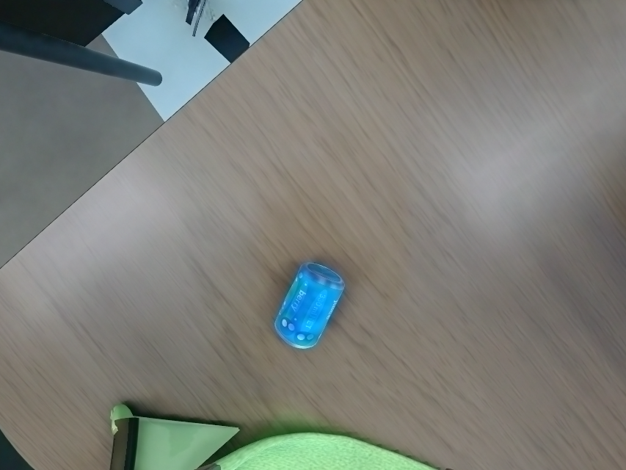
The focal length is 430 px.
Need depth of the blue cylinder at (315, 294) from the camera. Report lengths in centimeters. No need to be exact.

18 centimeters

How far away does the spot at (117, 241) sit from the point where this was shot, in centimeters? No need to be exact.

20 centimeters

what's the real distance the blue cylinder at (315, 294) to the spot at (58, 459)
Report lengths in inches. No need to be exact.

7 inches

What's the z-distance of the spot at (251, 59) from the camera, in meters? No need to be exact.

0.18 meters

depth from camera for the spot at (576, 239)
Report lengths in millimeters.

196 millimeters

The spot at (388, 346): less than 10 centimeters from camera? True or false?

false

